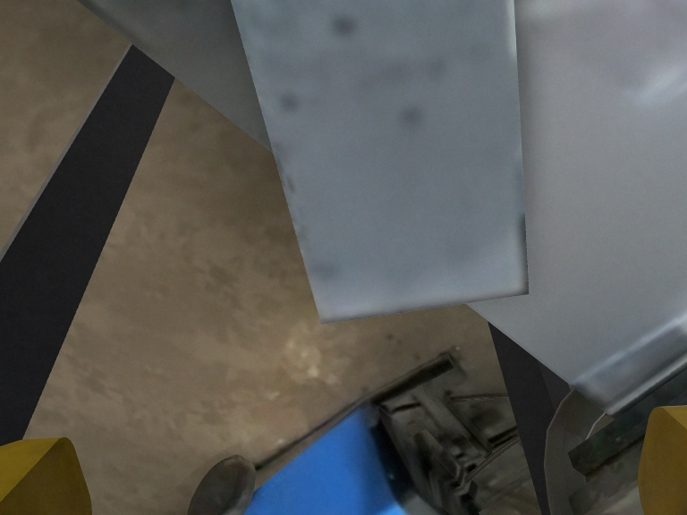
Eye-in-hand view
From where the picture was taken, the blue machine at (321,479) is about 1.23 m away.
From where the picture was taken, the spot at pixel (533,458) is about 0.71 m away.
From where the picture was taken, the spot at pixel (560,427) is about 0.27 m away.
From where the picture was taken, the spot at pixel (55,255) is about 0.42 m away.
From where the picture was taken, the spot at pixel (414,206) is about 0.14 m away.
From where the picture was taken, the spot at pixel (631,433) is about 0.17 m away.
